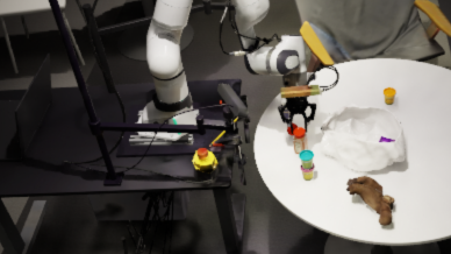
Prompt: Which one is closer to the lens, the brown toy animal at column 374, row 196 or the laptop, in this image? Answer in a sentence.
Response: The brown toy animal is closer to the camera.

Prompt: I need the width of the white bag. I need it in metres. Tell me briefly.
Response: 0.29 m wide.

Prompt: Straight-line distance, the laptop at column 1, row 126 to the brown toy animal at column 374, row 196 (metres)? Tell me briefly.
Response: 1.45 m

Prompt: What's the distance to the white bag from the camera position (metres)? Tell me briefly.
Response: Looks like 2.29 m.

